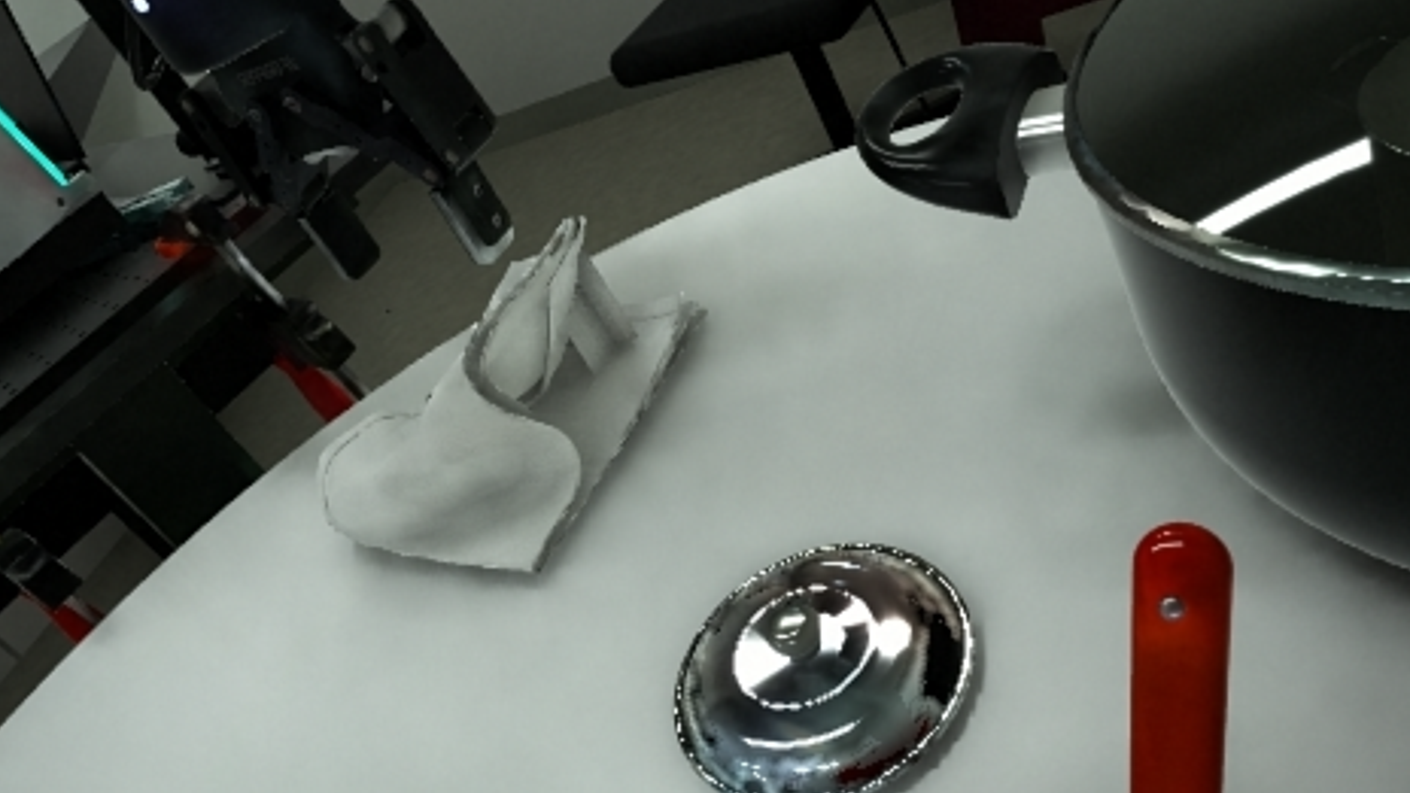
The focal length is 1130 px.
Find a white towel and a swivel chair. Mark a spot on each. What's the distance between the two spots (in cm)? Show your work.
White towel: pixel (539, 439), depth ≈ 48.4 cm
Swivel chair: pixel (712, 19), depth ≈ 172.2 cm
Gap across the image ≈ 61.1 cm
Depth gap = 172.2 - 48.4 = 123.8 cm
Straight-line distance = sqrt(gap across the image^2 + depth gap^2) = sqrt(61.1^2 + 123.8^2) = 138.1 cm
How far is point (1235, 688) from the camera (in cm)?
28.5
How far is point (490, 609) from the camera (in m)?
0.459
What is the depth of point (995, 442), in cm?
39.1
